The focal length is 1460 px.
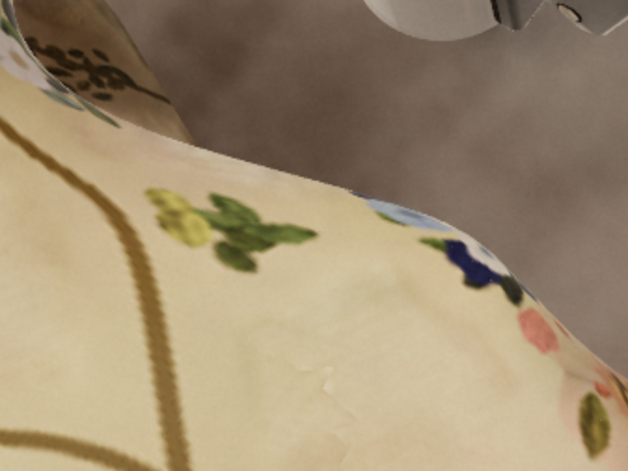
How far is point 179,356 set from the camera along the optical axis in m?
0.159

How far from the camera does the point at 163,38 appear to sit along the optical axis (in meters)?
0.364

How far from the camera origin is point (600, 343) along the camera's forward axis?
0.341 metres

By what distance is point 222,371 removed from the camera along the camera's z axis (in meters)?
0.159

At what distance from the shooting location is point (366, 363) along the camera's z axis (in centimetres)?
16.1

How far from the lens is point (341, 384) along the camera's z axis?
0.160 meters

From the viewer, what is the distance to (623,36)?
0.339m

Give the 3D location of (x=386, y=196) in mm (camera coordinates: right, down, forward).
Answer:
(18, -9, 352)

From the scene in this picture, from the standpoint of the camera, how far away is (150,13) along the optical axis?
36.5cm

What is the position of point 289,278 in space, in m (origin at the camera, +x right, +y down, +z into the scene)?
(-0.003, 0.005, 0.165)

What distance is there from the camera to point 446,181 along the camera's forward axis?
34.9cm
